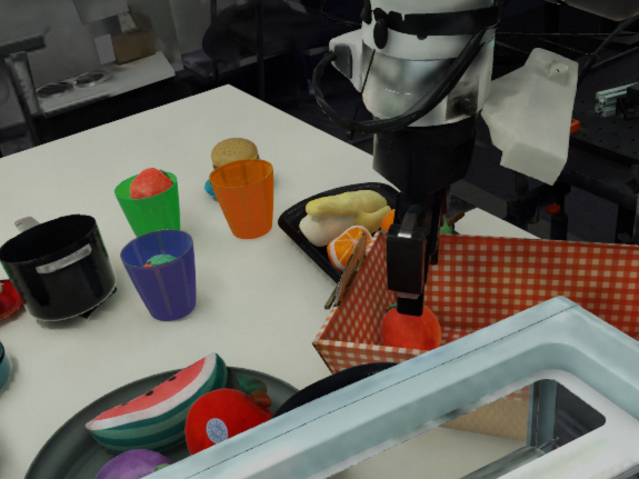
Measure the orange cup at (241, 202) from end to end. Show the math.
Physical size ~ 10.0 cm
Opposite edges: (241, 160), (241, 238)
Apparent size = 238 - 160 = 78 px
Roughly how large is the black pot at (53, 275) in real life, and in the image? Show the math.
Physical size ~ 10.8 cm
Opposite edges: (12, 283), (106, 249)
Apparent size = sqrt((106 - 12)**2 + (283 - 249)**2) = 100 px
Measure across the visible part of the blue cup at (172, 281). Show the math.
Physical size ~ 10.0 cm
Opposite edges: (148, 232), (188, 313)
Apparent size = sqrt((188 - 148)**2 + (313 - 232)**2) = 90 px
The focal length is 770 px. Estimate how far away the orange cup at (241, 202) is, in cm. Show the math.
Depth = focal length * physical size / apparent size = 770 * 10.0 / 78 = 98.7 cm
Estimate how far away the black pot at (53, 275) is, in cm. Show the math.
Depth = focal length * physical size / apparent size = 770 * 10.8 / 100 = 83.2 cm
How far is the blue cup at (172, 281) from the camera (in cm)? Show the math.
Depth = focal length * physical size / apparent size = 770 * 10.0 / 90 = 85.6 cm
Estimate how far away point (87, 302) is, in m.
0.844
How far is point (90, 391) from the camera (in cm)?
75.9
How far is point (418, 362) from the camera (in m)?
0.402
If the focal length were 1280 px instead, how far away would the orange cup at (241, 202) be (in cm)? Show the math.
Depth = focal length * physical size / apparent size = 1280 * 10.0 / 78 = 164.1 cm
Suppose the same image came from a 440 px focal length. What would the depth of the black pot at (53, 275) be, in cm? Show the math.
Depth = focal length * physical size / apparent size = 440 * 10.8 / 100 = 47.5 cm
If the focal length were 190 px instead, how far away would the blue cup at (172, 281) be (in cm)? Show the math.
Depth = focal length * physical size / apparent size = 190 * 10.0 / 90 = 21.1 cm
